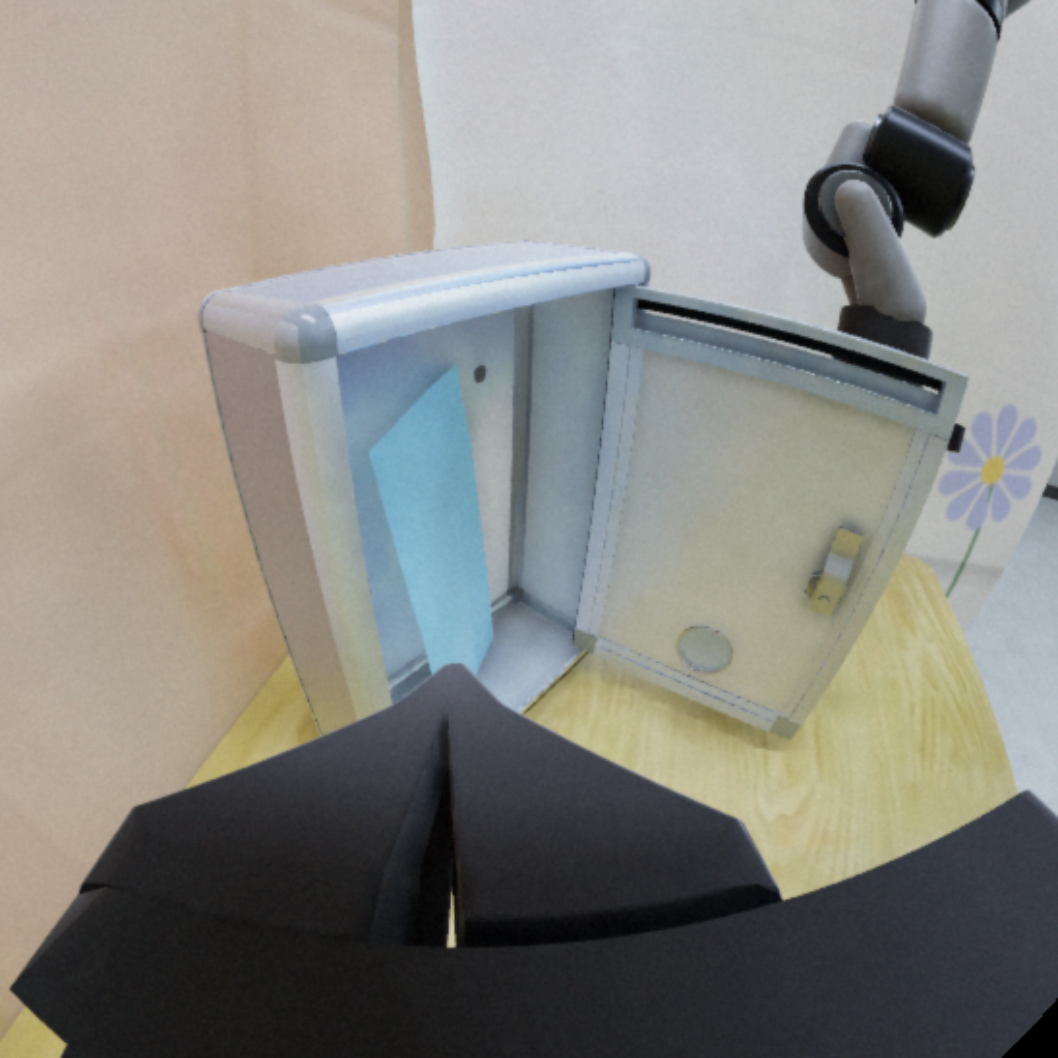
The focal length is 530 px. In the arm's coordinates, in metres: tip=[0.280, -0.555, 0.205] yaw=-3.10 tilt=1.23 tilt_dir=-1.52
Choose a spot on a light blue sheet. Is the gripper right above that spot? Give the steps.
Light blue sheet: pixel (422, 503)
Spot straight below the gripper: (469, 921)
Error right in the image: about -0.019 m
Error up in the image: about 0.142 m
Image right, in the arm's axes = (cos(yaw), sin(yaw)) = (cos(-3.10), sin(-3.10)) = (-0.999, -0.042)
Image up, in the arm's axes = (-sin(yaw), cos(yaw)) = (0.042, -0.999)
Move = error right * image right + error up * image up = -0.019 * (-0.999, -0.042) + 0.142 * (0.042, -0.999) = (0.025, -0.141) m
New position = tip + move = (0.280, -0.555) + (0.025, -0.141) = (0.305, -0.696) m
Length of the move = sqrt(0.025^2 + (-0.141)^2) = 0.143 m
Lined up (within 0.02 m)? 0.143 >= 0.02, so no
